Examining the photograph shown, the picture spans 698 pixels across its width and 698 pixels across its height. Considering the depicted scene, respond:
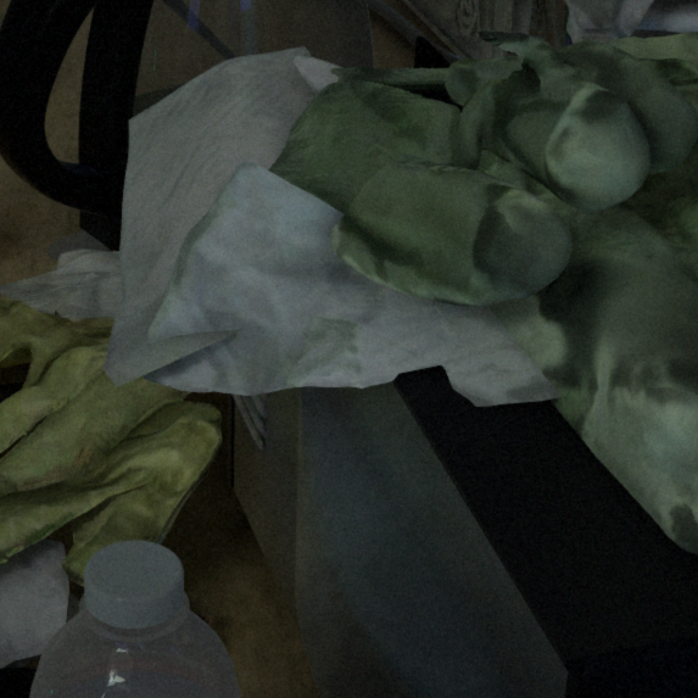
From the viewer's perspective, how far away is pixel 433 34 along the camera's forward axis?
4.728ft

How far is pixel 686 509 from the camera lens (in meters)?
0.66

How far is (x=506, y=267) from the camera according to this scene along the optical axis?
2.233 ft

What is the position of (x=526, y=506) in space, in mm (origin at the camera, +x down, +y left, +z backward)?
(47, -53, -678)

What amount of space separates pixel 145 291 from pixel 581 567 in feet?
0.84

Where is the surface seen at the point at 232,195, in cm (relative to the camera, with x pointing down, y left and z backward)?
(-5.2, 3.9, -75.8)

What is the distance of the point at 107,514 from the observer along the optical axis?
35.94 inches

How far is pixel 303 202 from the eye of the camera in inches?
29.81

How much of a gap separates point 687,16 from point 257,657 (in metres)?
0.49

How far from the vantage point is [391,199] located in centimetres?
72.2

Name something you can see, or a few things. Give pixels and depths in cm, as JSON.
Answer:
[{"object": "crumpled napkin", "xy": [96, 291], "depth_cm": 97.5}, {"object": "pale green cloth", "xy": [663, 311], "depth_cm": 69.4}]

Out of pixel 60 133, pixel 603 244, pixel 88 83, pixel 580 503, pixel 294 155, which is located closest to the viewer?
pixel 580 503

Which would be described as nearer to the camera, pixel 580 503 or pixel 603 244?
pixel 580 503

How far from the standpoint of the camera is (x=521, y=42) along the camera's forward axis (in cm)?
93.1

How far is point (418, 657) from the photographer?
0.71 m

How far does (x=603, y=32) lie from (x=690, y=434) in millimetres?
621

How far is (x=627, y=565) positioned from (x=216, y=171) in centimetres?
27.5

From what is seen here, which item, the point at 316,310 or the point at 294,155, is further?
the point at 294,155
